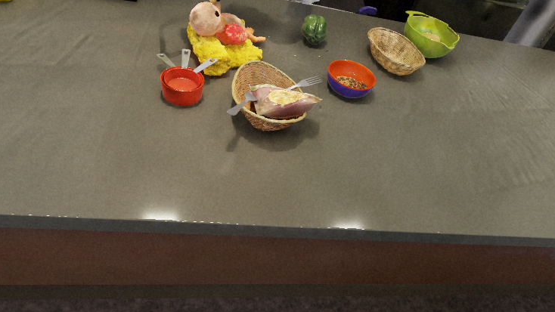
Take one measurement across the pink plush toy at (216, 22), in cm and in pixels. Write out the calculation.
Physical size ~ 15.3 cm
Edges: (196, 4), (241, 44)
Size in pixels = sqrt((241 - 196)**2 + (44 - 4)**2) = 60 px
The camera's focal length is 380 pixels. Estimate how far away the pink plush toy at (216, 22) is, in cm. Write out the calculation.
Depth = focal length * physical size / size in pixels = 380 * 15.3 / 60 = 96.9 cm
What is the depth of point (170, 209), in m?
0.673
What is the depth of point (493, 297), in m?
1.816
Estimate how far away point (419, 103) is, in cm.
111.5
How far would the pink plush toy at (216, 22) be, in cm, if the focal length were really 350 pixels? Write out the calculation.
Depth = focal length * physical size / size in pixels = 350 * 15.3 / 60 = 89.2 cm
